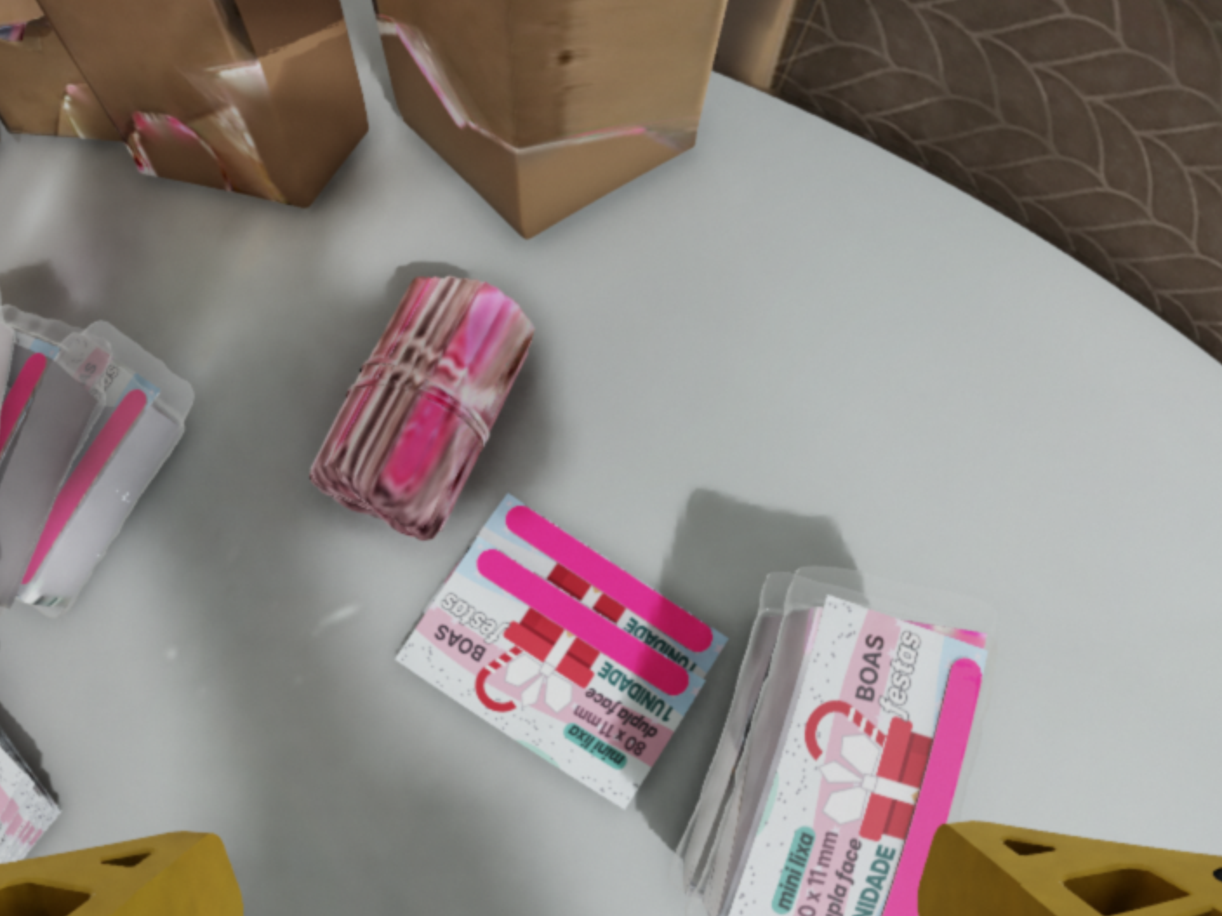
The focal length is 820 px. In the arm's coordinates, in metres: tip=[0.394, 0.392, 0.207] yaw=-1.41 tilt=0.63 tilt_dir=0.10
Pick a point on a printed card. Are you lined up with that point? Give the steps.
Printed card: pixel (617, 732)
Spot straight below the gripper: (560, 784)
Gap right in the picture ≈ 0.019 m
Gap up in the picture ≈ 0.017 m
Picture right, in the arm's axes = (cos(yaw), sin(yaw)) = (cos(-1.41), sin(-1.41)) = (0.160, -0.987)
Picture up, in the arm's axes = (-sin(yaw), cos(yaw)) = (0.987, 0.160)
Move = gap right × picture right + gap up × picture up = 0.019 × (0.160, -0.987) + 0.017 × (0.987, 0.160) = (0.020, -0.016) m
New position = tip + move = (0.394, 0.392) + (0.020, -0.016) = (0.414, 0.376) m
Length of the move = √(0.020² + (-0.016)²) = 0.026 m
Lined up (within 0.02 m)? 0.026 ≥ 0.02, so no
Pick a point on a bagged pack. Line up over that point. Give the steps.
Bagged pack: pixel (823, 838)
Spot straight below the gripper: (560, 784)
Gap right in the picture ≈ 0.063 m
Gap up in the picture ≈ -0.011 m
Picture right, in the arm's axes = (cos(yaw), sin(yaw)) = (cos(-1.41), sin(-1.41)) = (0.160, -0.987)
Picture up, in the arm's axes = (-sin(yaw), cos(yaw)) = (0.987, 0.160)
Move = gap right × picture right + gap up × picture up = 0.063 × (0.160, -0.987) + (-0.011) × (0.987, 0.160) = (-0.001, -0.064) m
New position = tip + move = (0.394, 0.392) + (-0.001, -0.064) = (0.393, 0.328) m
Length of the move = √((-0.001)² + (-0.064)²) = 0.064 m
Lined up before the move (within 0.02 m)? 0.064 ≥ 0.02, so no
